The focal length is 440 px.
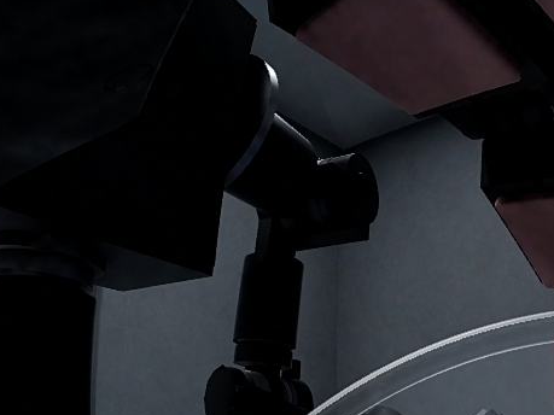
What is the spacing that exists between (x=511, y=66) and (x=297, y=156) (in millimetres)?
578

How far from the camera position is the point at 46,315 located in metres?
0.315

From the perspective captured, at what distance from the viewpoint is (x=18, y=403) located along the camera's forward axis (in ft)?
0.920

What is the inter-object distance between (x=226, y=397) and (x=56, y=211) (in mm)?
414

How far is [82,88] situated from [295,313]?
27.27 inches

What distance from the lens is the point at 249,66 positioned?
0.572m

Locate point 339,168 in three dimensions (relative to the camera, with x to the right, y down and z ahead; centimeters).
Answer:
(9.6, -6.2, 69.0)

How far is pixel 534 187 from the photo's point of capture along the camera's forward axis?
0.075 metres

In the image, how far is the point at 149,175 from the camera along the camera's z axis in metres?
0.392

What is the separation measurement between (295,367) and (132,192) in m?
0.476

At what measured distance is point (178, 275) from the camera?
1.441 feet

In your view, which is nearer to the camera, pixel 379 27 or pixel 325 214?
pixel 379 27

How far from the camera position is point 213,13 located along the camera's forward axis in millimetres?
491

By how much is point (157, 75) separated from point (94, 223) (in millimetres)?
158

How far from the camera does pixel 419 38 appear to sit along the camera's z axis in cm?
5.6

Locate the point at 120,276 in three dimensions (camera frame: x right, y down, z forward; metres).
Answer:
(-0.171, 0.066, 0.458)

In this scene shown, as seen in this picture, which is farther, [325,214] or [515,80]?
[325,214]

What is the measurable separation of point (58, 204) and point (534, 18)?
332mm

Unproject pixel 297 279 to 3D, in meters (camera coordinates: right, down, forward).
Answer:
(0.034, 0.119, 0.730)

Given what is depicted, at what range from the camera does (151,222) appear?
386mm
